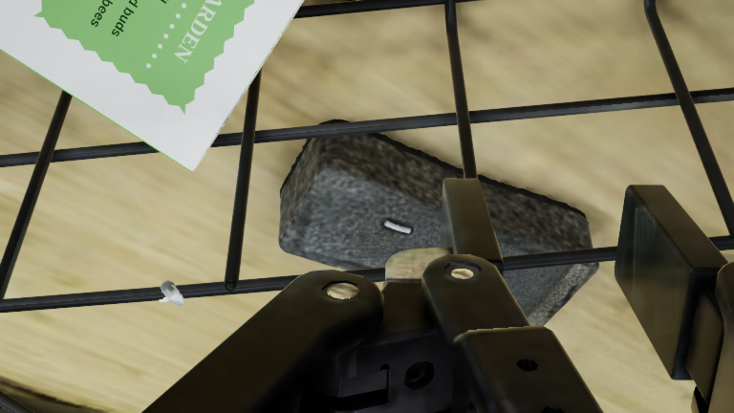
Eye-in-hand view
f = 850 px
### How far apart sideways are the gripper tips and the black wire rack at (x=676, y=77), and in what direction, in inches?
Estimate: 2.2 in right.

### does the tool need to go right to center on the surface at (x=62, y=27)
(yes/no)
no

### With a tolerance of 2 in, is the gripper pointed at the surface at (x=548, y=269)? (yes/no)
no

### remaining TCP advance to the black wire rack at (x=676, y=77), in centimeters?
10.0 cm along the approach axis.

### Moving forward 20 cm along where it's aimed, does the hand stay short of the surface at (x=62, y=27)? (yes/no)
no

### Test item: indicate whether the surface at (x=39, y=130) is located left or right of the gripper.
From what I can see, left.

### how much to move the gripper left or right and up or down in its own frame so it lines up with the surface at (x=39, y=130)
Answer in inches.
Move 6.7 in left and 1.4 in down.

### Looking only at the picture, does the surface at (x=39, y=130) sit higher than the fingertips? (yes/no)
Yes.

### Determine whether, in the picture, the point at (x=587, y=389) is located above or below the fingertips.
In the picture, the point at (x=587, y=389) is below the fingertips.

